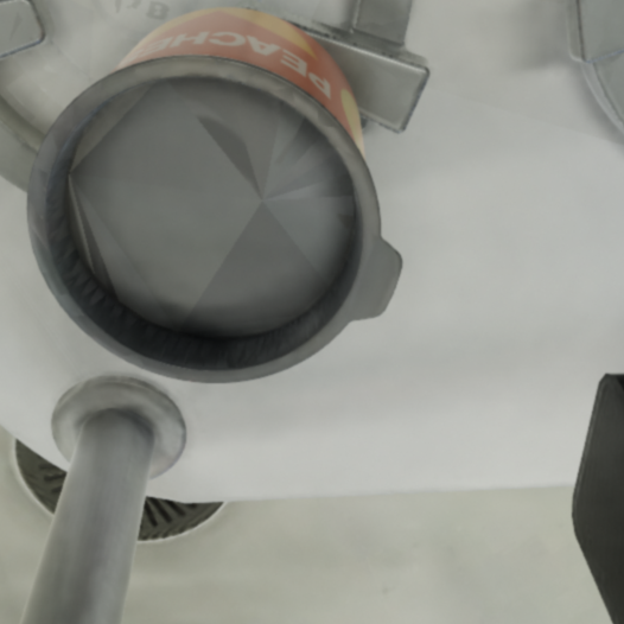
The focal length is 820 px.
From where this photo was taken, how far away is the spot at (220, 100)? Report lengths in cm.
Approximately 15.0 cm
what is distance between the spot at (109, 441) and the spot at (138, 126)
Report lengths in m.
Approximately 0.128 m
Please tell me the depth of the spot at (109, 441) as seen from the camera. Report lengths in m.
Approximately 0.252 m
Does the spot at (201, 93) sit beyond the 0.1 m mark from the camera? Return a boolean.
True
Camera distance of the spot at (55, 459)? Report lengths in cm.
Approximately 28.2 cm
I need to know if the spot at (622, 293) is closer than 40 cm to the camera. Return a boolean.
True
